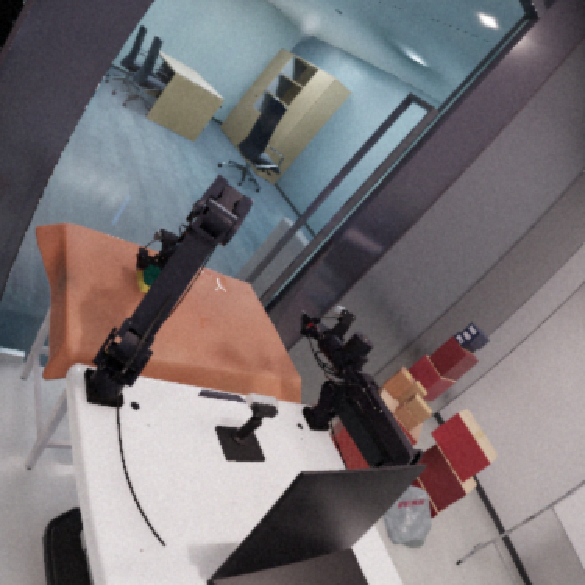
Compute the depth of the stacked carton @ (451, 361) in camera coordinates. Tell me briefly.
The estimated depth of the stacked carton @ (451, 361) from the camera is 2453mm.

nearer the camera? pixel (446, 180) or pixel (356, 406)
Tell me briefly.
Between pixel (446, 180) and pixel (356, 406), the one closer to the camera is pixel (356, 406).

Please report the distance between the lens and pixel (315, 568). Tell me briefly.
Pixel (315, 568) lies at roughly 662mm from the camera.

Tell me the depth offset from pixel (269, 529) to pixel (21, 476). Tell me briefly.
Taking pixel (269, 529) as the reference, pixel (21, 476) is farther away by 535mm.

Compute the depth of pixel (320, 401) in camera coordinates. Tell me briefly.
The estimated depth of pixel (320, 401) from the camera is 1051mm.

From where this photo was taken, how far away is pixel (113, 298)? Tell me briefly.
The distance between the lens and pixel (113, 298) is 959mm.

